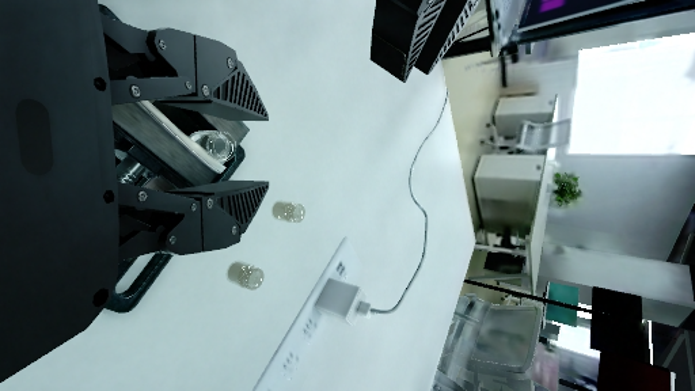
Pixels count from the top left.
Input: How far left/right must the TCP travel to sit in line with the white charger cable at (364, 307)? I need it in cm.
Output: 7 centimetres to the right
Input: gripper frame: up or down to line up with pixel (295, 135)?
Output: up
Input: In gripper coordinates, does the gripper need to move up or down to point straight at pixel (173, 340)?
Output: down
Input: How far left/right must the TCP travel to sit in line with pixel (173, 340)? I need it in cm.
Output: 8 centimetres to the left
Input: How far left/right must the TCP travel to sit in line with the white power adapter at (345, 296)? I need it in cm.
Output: 5 centimetres to the right
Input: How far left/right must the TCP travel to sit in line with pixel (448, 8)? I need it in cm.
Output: 13 centimetres to the right
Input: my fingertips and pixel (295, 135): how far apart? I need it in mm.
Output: 132 millimetres
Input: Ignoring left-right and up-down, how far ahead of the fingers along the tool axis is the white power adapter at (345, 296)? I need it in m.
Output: 0.15 metres
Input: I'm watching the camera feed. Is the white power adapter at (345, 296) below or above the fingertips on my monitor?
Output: below
